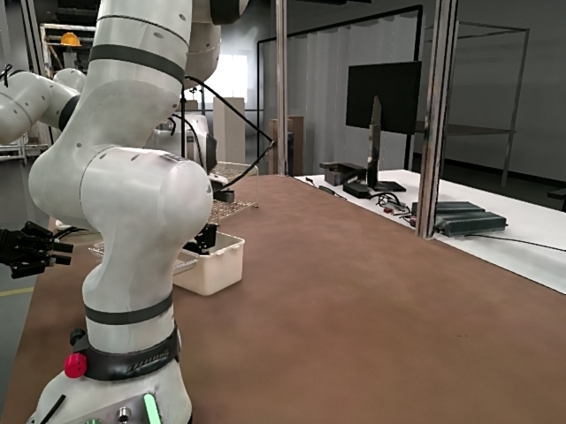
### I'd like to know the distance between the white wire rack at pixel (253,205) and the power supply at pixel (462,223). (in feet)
2.6

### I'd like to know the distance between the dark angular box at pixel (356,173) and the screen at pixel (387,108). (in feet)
1.1

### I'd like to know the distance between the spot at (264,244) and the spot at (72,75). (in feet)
2.4

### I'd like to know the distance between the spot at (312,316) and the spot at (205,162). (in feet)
1.3

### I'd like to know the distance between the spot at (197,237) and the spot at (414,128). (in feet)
4.1

